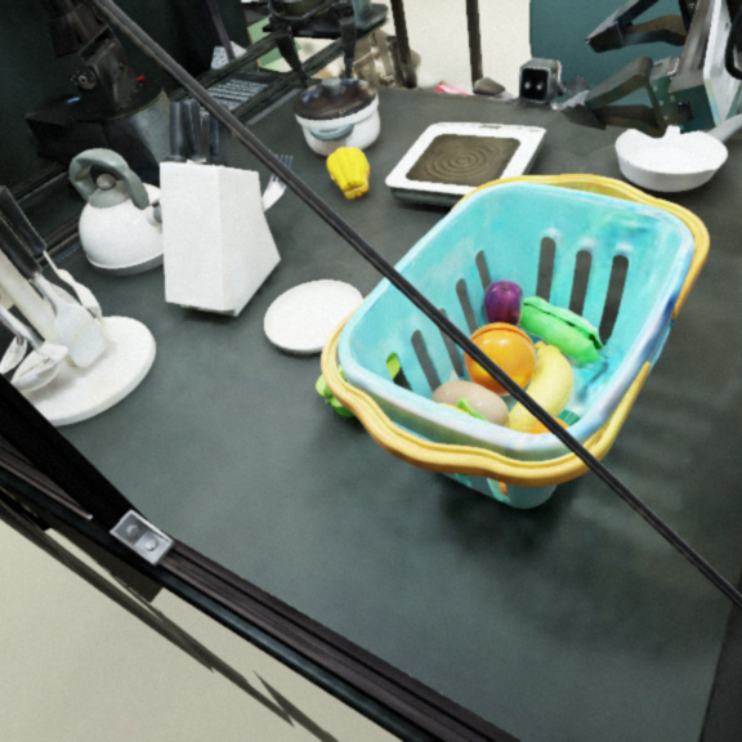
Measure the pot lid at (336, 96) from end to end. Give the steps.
Actual size: about 11.3 cm
Endpoints: (293, 111), (372, 85)
Size in pixels = sqrt((372 - 293)^2 + (111 - 85)^2) = 83 px
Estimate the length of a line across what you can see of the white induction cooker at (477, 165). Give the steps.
Actual size: about 15.8 cm
Endpoints: (399, 161), (530, 168)
Size in pixels = sqrt((530 - 399)^2 + (168 - 161)^2) = 131 px
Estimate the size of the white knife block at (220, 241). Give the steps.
Actual size: about 13.9 cm
Endpoints: (217, 166), (224, 314)
Size in pixels = sqrt((224 - 217)^2 + (314 - 166)^2) = 148 px
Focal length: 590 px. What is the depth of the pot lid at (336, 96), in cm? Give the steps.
Distance = focal length * actual size / size in pixels = 590 * 11.3 / 83 = 80.3 cm
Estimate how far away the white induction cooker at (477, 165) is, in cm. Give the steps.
Distance = focal length * actual size / size in pixels = 590 * 15.8 / 131 = 71.2 cm
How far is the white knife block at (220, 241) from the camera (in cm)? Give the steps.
Distance = focal length * actual size / size in pixels = 590 * 13.9 / 148 = 55.4 cm
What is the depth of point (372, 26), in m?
1.135
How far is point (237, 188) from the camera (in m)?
0.577
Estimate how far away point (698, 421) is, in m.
0.455
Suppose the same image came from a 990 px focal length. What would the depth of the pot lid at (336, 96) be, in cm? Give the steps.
Distance = focal length * actual size / size in pixels = 990 * 11.3 / 83 = 134.8 cm
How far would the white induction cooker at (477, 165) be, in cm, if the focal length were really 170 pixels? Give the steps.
Distance = focal length * actual size / size in pixels = 170 * 15.8 / 131 = 20.5 cm
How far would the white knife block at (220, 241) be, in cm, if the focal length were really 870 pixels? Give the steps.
Distance = focal length * actual size / size in pixels = 870 * 13.9 / 148 = 81.7 cm
